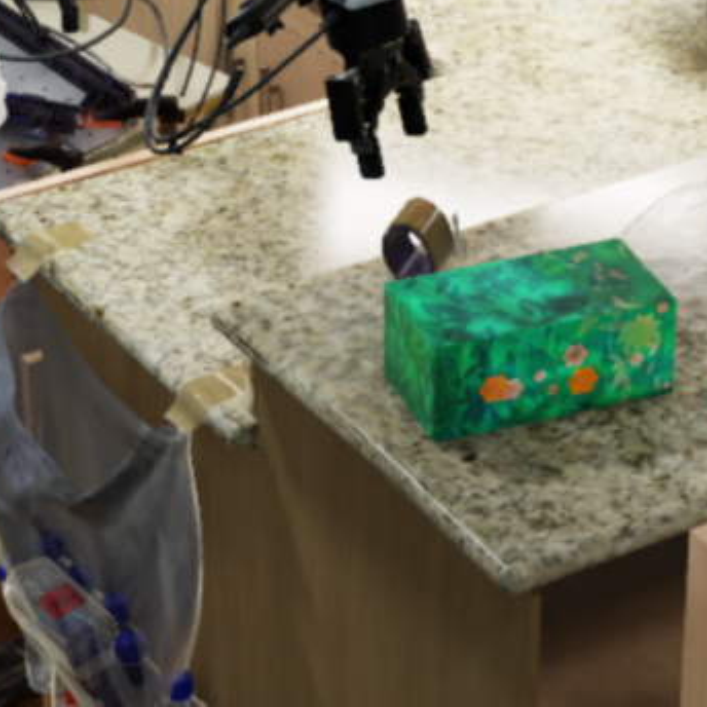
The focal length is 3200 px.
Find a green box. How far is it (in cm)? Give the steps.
Position in the image: (490, 340)
Endpoints: (384, 368), (675, 309)
Span in the image = sqrt((675 - 384)**2 + (368 - 309)**2) = 297 px
True span ~ 25.2 cm
Depth = focal length * true span / span in the image = 3200 * 25.2 / 297 = 271.5 cm
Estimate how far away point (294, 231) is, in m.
3.23
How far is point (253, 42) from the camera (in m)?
3.96
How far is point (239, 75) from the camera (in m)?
2.76
